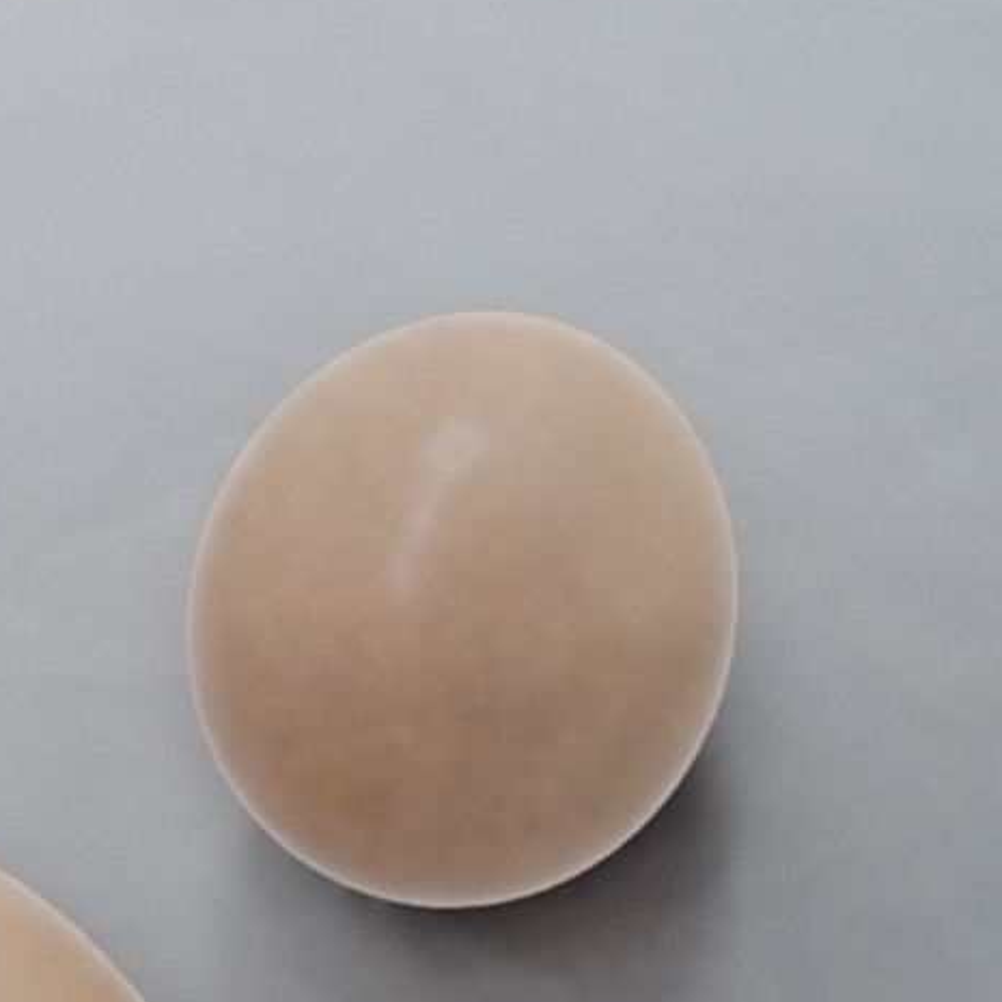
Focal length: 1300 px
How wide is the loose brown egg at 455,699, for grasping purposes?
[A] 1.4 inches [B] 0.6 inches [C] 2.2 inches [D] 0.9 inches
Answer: A
